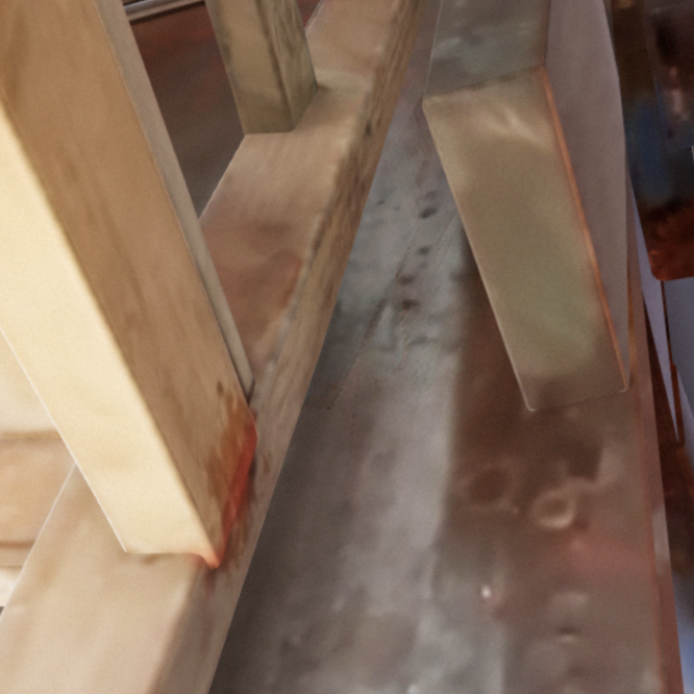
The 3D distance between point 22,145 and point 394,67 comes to twenty-three centimetres.
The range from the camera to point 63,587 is twenty-three centimetres.
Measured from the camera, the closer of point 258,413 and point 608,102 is point 258,413.
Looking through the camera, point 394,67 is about thirty-seven centimetres away.
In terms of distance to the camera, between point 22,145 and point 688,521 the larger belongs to point 688,521.
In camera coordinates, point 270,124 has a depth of thirty-three centimetres.
